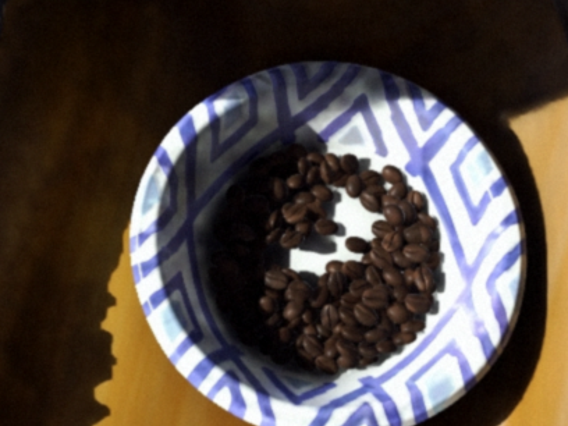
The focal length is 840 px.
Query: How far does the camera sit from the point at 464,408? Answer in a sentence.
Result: The camera is separated from the point at 464,408 by 34.0 centimeters.
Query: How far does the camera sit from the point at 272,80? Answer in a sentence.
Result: The camera is separated from the point at 272,80 by 34.1 centimeters.
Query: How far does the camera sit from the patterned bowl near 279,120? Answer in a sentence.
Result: The camera is separated from the patterned bowl near 279,120 by 35.4 centimeters.
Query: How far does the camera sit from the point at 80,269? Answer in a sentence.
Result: The camera is separated from the point at 80,269 by 34.8 centimeters.
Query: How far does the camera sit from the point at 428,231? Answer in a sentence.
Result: The camera is separated from the point at 428,231 by 35.4 centimeters.
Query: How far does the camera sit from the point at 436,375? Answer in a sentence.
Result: The camera is separated from the point at 436,375 by 31.1 centimeters.
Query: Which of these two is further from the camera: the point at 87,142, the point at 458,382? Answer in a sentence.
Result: Of the point at 87,142 and the point at 458,382, the more remote from the camera is the point at 87,142.
